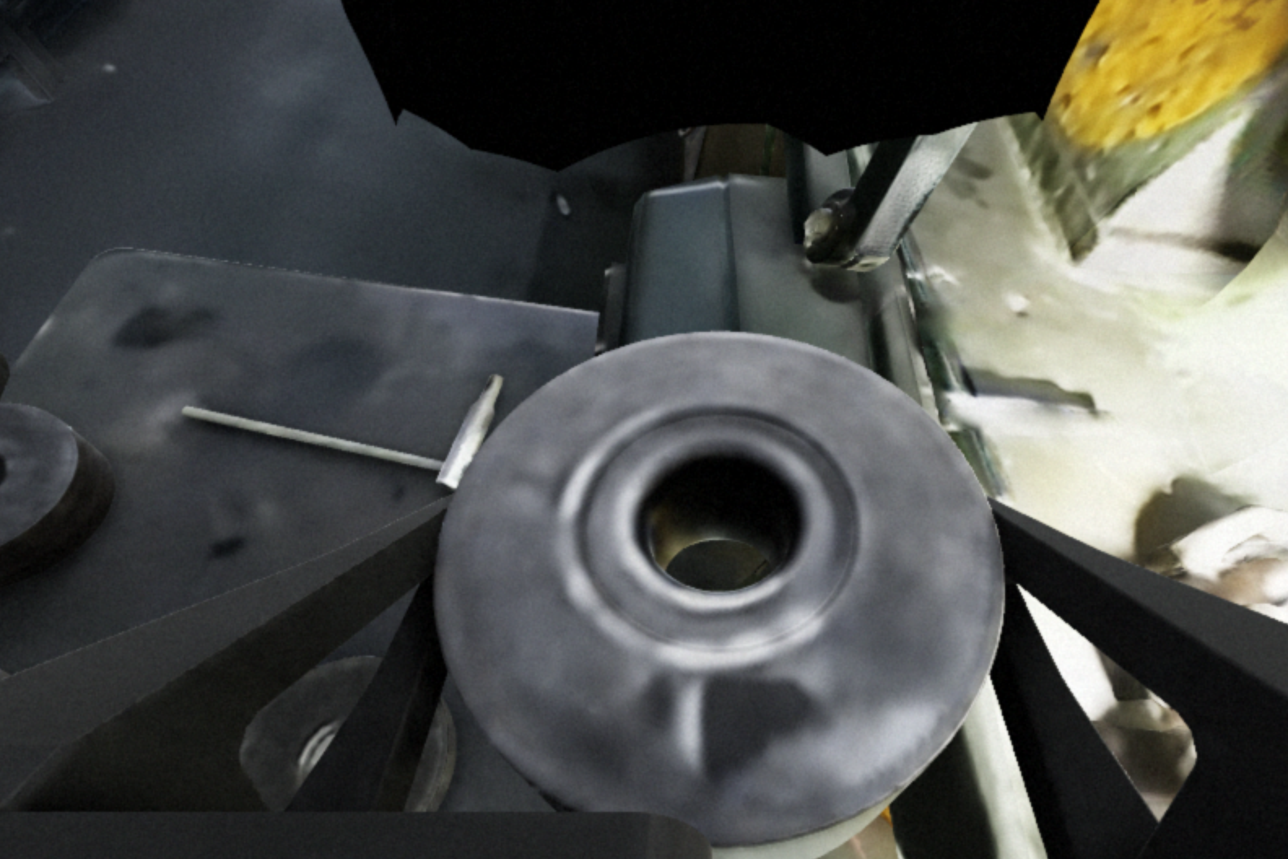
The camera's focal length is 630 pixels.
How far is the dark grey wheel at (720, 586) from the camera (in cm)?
10.8
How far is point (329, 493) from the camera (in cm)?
41.1
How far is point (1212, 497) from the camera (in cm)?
31.1
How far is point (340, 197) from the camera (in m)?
1.259
